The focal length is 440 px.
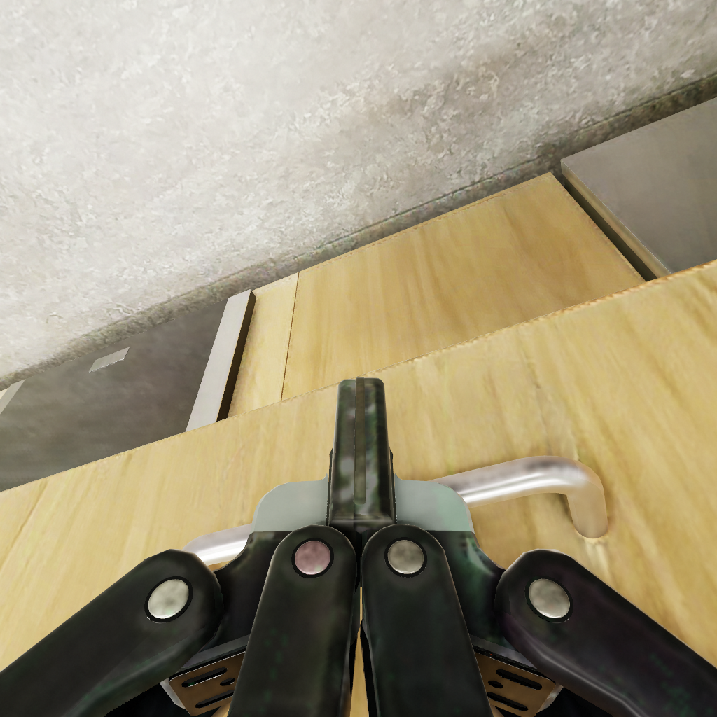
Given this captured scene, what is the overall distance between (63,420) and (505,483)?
2.789 feet

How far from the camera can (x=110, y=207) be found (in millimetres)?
826

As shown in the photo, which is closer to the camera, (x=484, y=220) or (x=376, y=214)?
(x=484, y=220)

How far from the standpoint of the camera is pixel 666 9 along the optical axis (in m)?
0.642

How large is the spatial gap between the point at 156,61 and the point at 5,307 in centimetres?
65.9

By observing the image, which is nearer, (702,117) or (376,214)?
(702,117)

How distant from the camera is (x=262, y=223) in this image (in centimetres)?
85.5

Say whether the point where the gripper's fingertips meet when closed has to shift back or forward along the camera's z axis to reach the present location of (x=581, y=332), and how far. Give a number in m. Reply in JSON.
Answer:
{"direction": "forward", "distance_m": 0.042}

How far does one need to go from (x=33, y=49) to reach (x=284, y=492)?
2.924ft

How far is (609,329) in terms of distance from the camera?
0.469ft

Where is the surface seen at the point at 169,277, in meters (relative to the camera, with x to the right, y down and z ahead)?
(-0.401, -0.171, 0.934)

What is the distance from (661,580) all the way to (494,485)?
0.141 ft

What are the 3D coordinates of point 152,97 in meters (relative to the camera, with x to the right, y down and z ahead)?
(-0.329, -0.416, 0.704)

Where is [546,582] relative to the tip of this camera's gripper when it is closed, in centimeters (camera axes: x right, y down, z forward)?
(2.4, 1.7, -4.8)

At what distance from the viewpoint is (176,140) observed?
2.456 ft

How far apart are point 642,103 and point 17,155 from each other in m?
1.056

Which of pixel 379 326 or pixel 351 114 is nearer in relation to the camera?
pixel 379 326

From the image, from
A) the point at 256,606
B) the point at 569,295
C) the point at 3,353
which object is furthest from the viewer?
the point at 3,353

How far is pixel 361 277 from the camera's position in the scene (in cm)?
71.6

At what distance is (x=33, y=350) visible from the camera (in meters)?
1.066

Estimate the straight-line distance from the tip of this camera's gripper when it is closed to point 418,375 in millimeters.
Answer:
63

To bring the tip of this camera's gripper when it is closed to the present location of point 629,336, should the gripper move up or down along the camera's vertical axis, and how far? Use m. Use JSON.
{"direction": "up", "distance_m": 0.019}

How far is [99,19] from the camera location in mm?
635

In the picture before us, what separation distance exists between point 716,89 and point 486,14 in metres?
0.406

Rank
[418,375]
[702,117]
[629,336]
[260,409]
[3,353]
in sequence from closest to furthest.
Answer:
[629,336] < [418,375] < [260,409] < [702,117] < [3,353]

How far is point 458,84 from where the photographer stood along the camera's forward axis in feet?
2.300

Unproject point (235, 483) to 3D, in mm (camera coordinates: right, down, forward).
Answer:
(-46, 47, 164)
